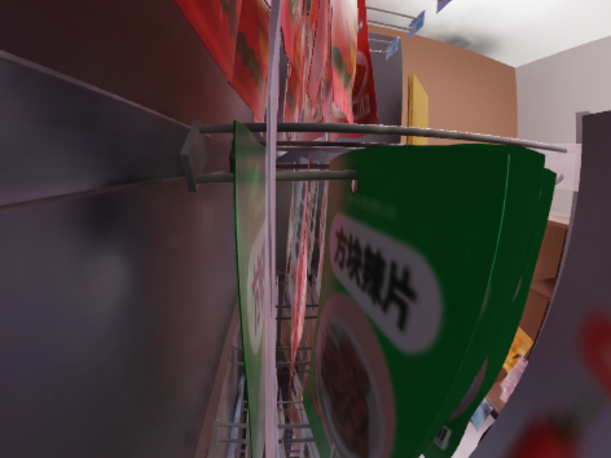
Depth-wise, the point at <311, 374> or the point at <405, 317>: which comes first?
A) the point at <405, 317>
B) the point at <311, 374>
A) the point at <405, 317>
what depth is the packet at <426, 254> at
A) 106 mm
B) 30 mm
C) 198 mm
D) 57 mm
A) 106 mm
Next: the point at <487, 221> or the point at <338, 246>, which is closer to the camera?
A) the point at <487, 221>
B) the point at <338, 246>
A) the point at <487, 221>
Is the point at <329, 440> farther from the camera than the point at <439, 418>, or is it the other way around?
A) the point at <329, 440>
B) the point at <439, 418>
A) the point at <329, 440>
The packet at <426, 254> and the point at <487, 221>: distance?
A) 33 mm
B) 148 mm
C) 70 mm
A) 33 mm
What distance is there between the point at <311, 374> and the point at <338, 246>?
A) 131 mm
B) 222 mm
A) 131 mm
